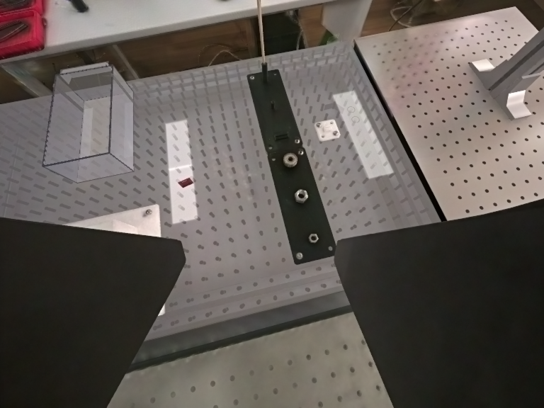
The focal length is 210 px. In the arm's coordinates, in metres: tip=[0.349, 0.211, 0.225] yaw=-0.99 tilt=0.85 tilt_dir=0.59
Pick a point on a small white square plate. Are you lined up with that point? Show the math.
Small white square plate: pixel (326, 126)
Spot straight below the gripper: (271, 270)
Error right in the picture ≈ 0.104 m
Error up in the picture ≈ 0.255 m
Picture right, in the arm's axes = (cos(yaw), sin(yaw)) = (cos(-0.99), sin(-0.99)) = (0.549, -0.836)
Picture up, in the arm's axes = (-sin(yaw), cos(yaw)) = (0.836, 0.549)
Move = error right · picture right + error up · picture up = 0.104 · (0.549, -0.836) + 0.255 · (0.836, 0.549) = (0.270, 0.053) m
New position = tip + move = (0.349, 0.211) + (0.270, 0.053) = (0.619, 0.264) m
Distance to move = √(0.270² + 0.053²) = 0.275 m
Lined up (within 0.02 m)? 0.275 ≥ 0.02, so no
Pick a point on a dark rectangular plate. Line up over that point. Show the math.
Dark rectangular plate: pixel (268, 94)
Spot straight below the gripper: (271, 270)
Error right in the picture ≈ -0.004 m
Error up in the picture ≈ 0.341 m
Picture right, in the arm's axes = (cos(yaw), sin(yaw)) = (cos(-0.99), sin(-0.99)) = (0.549, -0.836)
Picture up, in the arm's axes = (-sin(yaw), cos(yaw)) = (0.836, 0.549)
Move = error right · picture right + error up · picture up = -0.004 · (0.549, -0.836) + 0.341 · (0.836, 0.549) = (0.283, 0.191) m
New position = tip + move = (0.349, 0.211) + (0.283, 0.191) = (0.632, 0.402) m
Distance to move = √(0.283² + 0.191²) = 0.341 m
Lined up to begin with (within 0.02 m)? 0.341 ≥ 0.02, so no
